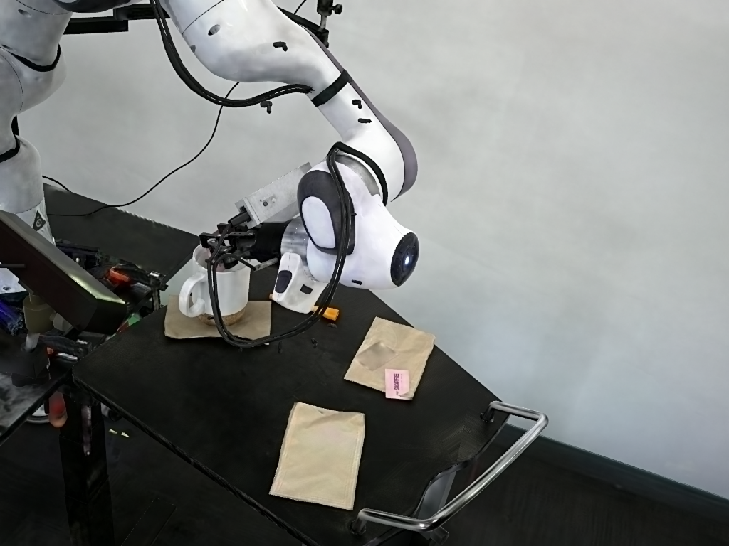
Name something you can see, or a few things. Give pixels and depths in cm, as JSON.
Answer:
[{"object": "pink sweetener sachet", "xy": [394, 379], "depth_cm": 121.1}, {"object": "beige paper", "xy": [316, 472], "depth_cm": 105.2}]

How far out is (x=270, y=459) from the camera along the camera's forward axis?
106.1 cm

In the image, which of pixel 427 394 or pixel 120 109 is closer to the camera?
pixel 427 394

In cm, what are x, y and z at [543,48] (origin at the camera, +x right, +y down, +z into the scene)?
(39.6, -49.7, 177.7)

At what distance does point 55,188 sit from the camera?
1.634m

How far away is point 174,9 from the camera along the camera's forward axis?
0.918 metres

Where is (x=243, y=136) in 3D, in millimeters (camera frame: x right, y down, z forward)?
(-323, -367, 2151)

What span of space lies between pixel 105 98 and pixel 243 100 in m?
1.399

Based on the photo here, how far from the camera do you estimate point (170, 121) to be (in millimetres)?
2201

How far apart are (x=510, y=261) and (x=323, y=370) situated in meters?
1.005

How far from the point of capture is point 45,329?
0.697 metres

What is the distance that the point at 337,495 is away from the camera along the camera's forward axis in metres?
1.027

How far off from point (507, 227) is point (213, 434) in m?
1.169

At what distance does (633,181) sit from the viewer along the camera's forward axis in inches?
73.86

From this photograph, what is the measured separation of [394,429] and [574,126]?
1.009 meters

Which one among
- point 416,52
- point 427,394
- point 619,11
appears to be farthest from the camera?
point 416,52

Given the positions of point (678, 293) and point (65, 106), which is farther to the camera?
point (65, 106)

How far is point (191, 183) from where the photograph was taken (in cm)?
229.3
